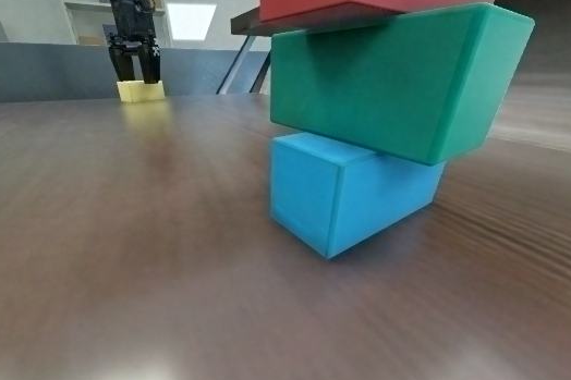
Edge to edge, the green beam at pixel <384, 88> spans 3.1 cm.
The actual distance between the blue beam at pixel <343, 186> and the green beam at pixel <384, 88> is close to 2.4 cm.
